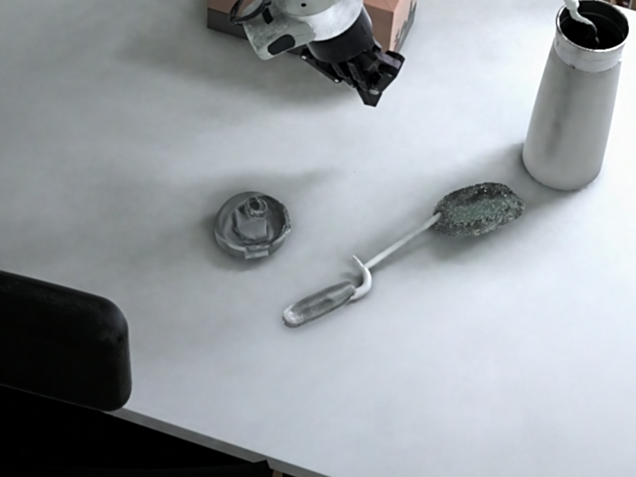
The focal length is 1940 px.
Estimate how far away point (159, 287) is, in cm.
212.5
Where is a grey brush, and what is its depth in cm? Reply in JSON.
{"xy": [496, 201], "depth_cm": 219.0}
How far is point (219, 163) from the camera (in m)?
2.26
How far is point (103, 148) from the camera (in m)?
2.25
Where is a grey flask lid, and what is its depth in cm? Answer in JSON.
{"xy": [266, 231], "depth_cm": 217.7}
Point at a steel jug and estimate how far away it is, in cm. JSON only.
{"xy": [565, 159], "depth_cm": 224.4}
